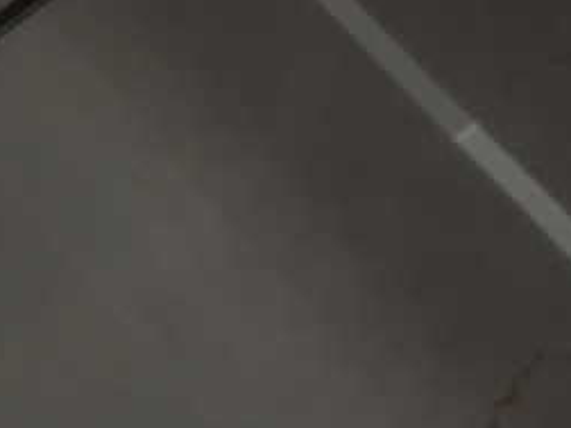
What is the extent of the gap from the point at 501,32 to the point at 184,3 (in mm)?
108

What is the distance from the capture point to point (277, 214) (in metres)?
0.283

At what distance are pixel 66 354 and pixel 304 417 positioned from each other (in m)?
0.075

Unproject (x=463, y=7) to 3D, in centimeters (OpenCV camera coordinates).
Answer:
(6.0, -7.0, 31.0)

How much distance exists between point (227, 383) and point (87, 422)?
0.044 meters

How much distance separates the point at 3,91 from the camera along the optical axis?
284 mm

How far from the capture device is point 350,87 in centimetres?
29.8

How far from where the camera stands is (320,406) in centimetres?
26.7

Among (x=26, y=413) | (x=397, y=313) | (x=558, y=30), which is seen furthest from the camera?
(x=558, y=30)

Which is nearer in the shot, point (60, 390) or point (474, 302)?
point (60, 390)

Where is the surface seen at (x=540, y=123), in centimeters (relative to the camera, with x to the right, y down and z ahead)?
(8.3, -3.0, 30.1)

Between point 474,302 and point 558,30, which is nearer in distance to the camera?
point 474,302

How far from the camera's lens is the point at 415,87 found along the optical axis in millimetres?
300

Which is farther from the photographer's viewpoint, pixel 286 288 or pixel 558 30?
pixel 558 30

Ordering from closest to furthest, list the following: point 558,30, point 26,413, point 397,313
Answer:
point 26,413
point 397,313
point 558,30

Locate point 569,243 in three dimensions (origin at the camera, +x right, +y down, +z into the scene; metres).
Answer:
(0.090, 0.010, 0.291)

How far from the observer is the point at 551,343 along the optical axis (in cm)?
28.1

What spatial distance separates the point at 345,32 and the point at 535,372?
126 mm

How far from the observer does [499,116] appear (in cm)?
30.0

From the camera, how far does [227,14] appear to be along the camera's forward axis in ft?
0.985

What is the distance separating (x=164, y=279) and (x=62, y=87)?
0.239 feet

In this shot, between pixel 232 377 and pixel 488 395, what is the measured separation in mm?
78

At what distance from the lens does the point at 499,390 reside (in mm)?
275
